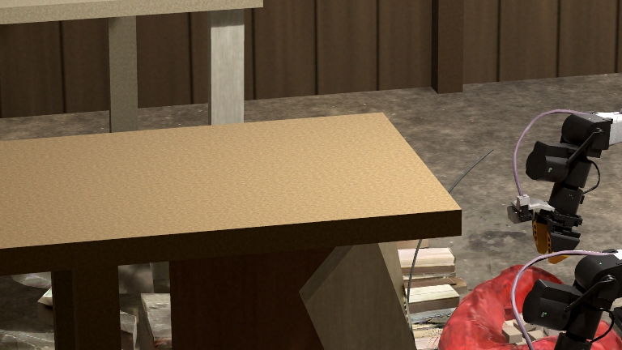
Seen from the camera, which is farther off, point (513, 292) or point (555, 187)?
point (555, 187)
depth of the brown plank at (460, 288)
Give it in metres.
4.42
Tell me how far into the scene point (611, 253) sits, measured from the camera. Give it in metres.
3.64
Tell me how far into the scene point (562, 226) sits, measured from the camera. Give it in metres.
4.17
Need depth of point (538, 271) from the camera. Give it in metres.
4.28
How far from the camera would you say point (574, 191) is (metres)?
4.18
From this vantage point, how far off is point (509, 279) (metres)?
4.29
